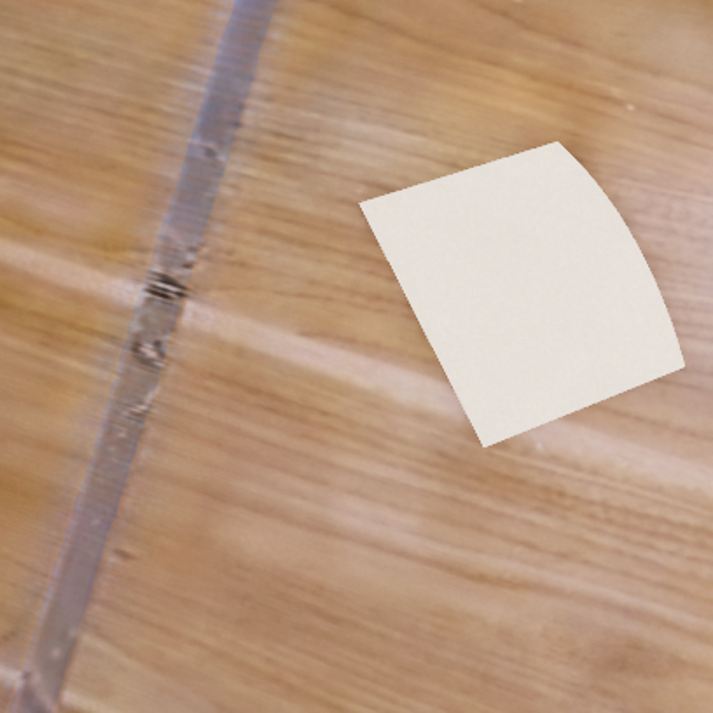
Please tell me the depth of the cream paper square as seen from the camera. Use centimeters. Round it. Return JSON.
=> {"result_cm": 64}
Width of the cream paper square please. Use centimeters. Round it. Return JSON.
=> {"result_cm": 9}
